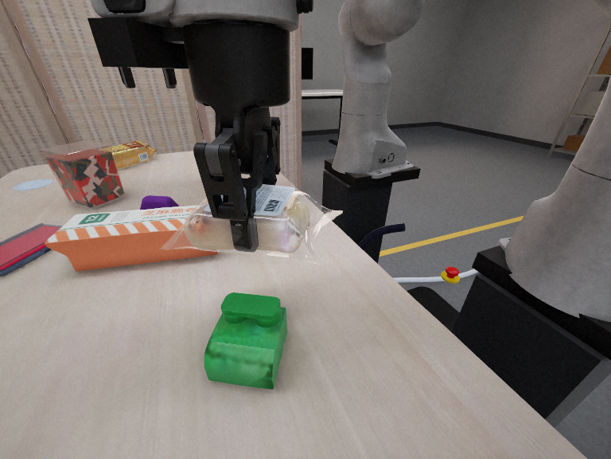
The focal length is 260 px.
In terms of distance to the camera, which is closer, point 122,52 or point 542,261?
point 122,52

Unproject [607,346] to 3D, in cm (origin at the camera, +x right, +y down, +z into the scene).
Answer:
(30.4, 11.7, 26.5)

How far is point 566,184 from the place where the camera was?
28.7 cm

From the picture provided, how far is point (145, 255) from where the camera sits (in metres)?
0.383

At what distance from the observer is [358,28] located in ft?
1.768

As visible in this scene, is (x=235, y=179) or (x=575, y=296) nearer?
(x=235, y=179)

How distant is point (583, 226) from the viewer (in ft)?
0.878

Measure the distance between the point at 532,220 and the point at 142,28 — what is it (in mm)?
440

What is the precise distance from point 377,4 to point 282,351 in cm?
57.2

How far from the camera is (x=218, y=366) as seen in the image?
0.229m

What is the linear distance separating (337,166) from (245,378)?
0.568 m

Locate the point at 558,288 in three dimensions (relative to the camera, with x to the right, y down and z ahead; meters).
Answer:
(0.279, 0.065, 0.291)

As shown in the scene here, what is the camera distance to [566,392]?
0.298m

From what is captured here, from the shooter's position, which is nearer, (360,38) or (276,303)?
(276,303)

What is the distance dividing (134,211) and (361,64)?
21.59 inches

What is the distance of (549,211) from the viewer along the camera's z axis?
306 mm

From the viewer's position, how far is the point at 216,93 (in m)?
0.177
